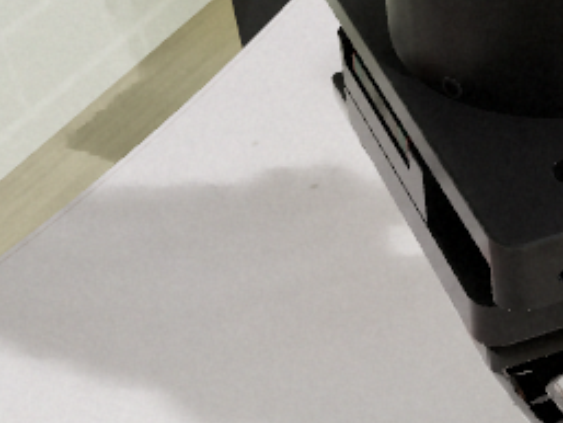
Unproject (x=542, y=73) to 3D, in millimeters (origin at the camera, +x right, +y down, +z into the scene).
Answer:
(39, -20, 198)

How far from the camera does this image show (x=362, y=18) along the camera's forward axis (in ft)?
0.76

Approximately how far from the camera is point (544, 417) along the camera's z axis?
24.9 cm

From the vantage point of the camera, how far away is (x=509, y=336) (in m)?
0.20

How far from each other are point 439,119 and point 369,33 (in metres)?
0.03

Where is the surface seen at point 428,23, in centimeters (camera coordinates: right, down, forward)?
(2.3, -2.9, 20.4)

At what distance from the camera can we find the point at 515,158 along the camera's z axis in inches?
7.74

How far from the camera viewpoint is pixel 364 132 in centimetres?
24.2

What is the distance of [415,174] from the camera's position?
8.36 inches

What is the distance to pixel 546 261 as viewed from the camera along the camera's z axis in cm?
18.5

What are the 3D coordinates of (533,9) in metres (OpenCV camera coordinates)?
(0.036, -0.029, 0.191)

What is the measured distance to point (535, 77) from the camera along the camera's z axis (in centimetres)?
19.8

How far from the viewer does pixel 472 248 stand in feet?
0.69
